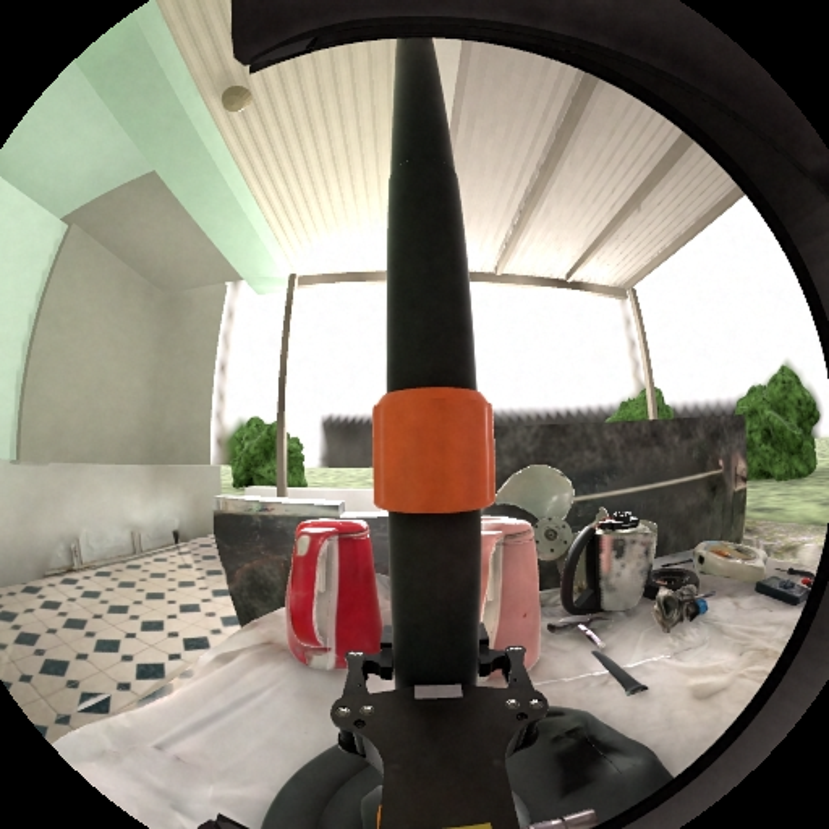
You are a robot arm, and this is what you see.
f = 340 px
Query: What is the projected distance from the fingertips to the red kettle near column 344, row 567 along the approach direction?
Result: About 29.9 centimeters.
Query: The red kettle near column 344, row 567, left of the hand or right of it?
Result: Left.
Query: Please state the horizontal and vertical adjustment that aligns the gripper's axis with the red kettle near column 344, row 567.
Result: 11.9 centimeters left, then 11.5 centimeters down.
